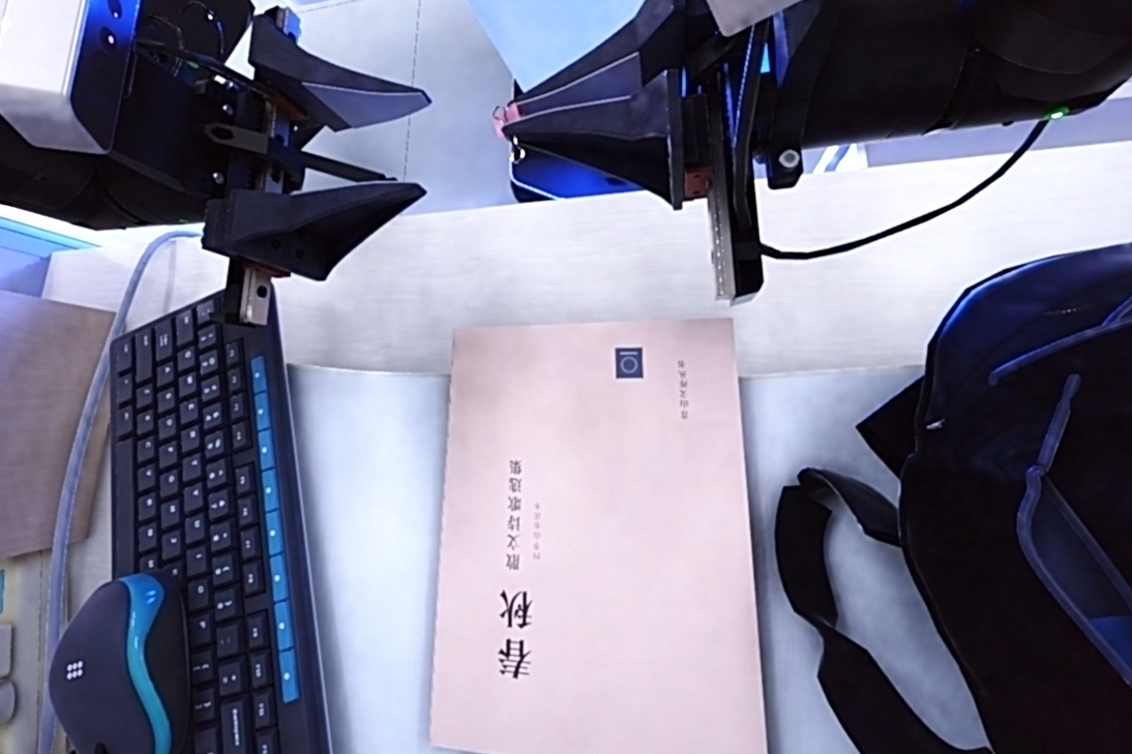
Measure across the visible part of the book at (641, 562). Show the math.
Physical span ≈ 16.4 cm
Opposite edges: (438, 570), (752, 558)
Apparent span = √((752 − 438)² + (570 − 558)²) = 314 px
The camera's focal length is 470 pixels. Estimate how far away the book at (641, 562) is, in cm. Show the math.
Distance = focal length × physical span / apparent span = 470 × 16.4 / 314 = 24.5 cm
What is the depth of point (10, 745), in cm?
34.6
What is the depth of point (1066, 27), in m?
0.122
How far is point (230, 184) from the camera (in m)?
0.222
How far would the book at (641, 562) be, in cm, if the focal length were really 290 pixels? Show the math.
Distance = focal length × physical span / apparent span = 290 × 16.4 / 314 = 15.1 cm
